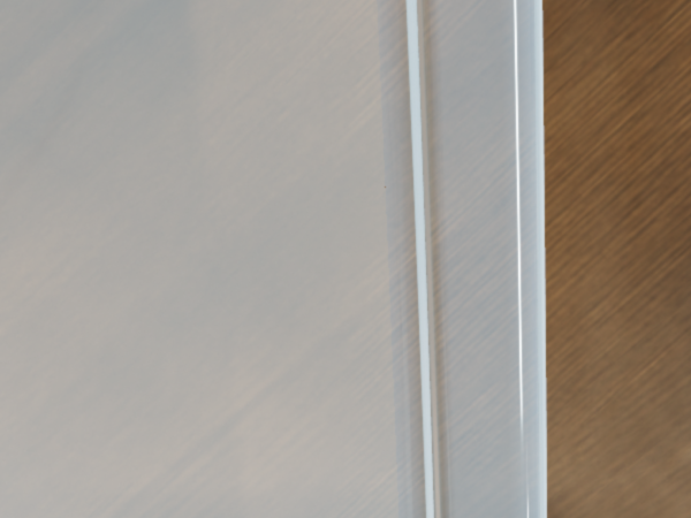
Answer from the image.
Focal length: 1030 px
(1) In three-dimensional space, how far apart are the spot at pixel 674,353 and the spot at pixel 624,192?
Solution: The real-world distance between the spot at pixel 674,353 and the spot at pixel 624,192 is approximately 34 mm.
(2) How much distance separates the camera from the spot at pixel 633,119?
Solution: The spot at pixel 633,119 sits 192 mm from the camera.
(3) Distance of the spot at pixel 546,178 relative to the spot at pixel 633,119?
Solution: From the spot at pixel 633,119 to the spot at pixel 546,178 it is 20 mm.
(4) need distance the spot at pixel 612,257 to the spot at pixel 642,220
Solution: The real-world distance between the spot at pixel 612,257 and the spot at pixel 642,220 is approximately 9 mm.
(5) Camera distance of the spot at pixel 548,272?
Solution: The range from the camera to the spot at pixel 548,272 is 198 mm.
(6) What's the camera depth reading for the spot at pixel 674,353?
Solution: The distance from the camera to the spot at pixel 674,353 is 199 mm.
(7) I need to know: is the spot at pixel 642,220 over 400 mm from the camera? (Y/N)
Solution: N.
